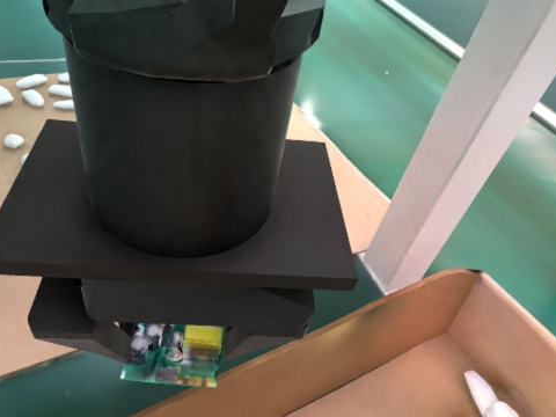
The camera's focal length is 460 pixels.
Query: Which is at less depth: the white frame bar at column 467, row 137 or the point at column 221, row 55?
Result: The point at column 221, row 55
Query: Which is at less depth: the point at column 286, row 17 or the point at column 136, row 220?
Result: The point at column 286, row 17
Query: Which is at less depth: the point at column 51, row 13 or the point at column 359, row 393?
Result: The point at column 51, row 13
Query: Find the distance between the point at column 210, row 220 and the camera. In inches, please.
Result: 4.6 inches
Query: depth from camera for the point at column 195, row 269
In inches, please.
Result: 4.8 inches
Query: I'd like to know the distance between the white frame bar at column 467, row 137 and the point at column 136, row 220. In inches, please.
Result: 9.3 inches
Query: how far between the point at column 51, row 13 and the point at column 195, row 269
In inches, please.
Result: 2.7 inches
